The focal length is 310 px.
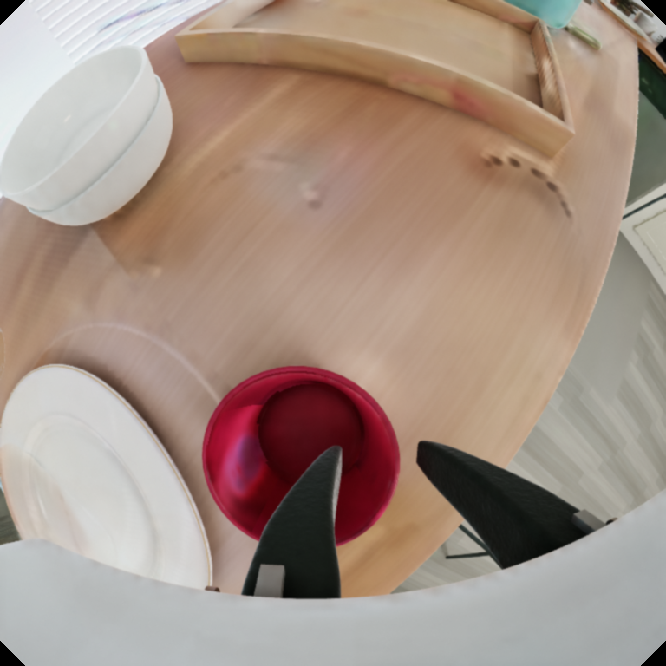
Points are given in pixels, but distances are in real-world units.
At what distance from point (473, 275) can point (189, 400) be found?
22.9 centimetres

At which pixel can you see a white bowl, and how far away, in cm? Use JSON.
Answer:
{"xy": [102, 96], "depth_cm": 18.3}

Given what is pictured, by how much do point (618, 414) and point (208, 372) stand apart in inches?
71.83

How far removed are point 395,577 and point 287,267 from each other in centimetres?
25.2

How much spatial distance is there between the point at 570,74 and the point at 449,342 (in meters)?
0.506

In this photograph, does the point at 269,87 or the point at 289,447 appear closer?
the point at 289,447

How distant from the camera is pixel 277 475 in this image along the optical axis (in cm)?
18.9

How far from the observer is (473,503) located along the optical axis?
0.091m

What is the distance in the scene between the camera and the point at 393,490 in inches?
4.82

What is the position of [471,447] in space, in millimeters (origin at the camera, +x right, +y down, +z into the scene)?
(101, 84, 202)

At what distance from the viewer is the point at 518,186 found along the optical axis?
22.9 cm

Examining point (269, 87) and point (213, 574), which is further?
point (269, 87)

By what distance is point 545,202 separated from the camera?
228mm

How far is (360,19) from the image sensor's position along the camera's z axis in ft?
0.822

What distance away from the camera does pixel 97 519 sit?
0.182m

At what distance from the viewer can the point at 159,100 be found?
16.7 cm

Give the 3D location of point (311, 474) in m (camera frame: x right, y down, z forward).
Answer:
(-0.007, 0.050, 0.102)

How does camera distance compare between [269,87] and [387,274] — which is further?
[269,87]
